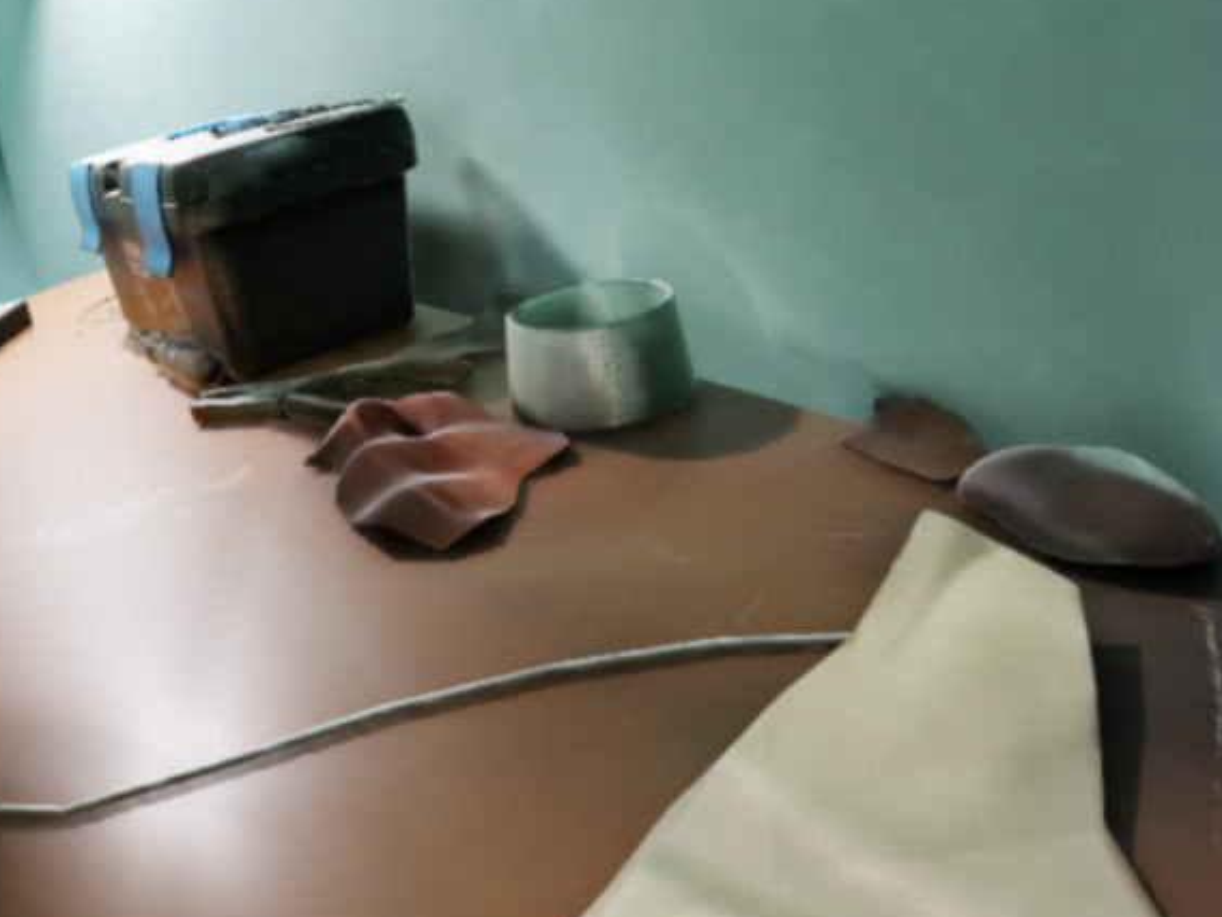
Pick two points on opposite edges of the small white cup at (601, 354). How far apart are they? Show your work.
True size ≈ 5.8 cm
Edge pixels: (507, 370), (688, 340)
Size in pixels = √((688 - 507)² + (370 - 340)²) = 183 px
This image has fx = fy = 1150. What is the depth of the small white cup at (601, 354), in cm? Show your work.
Distance = focal length · true size / size in pixels = 1150 · 5.8 / 183 = 36.4 cm
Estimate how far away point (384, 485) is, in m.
0.310
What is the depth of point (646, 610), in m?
0.253
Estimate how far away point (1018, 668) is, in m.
0.206
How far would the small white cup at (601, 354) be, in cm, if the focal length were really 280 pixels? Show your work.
Distance = focal length · true size / size in pixels = 280 · 5.8 / 183 = 8.9 cm
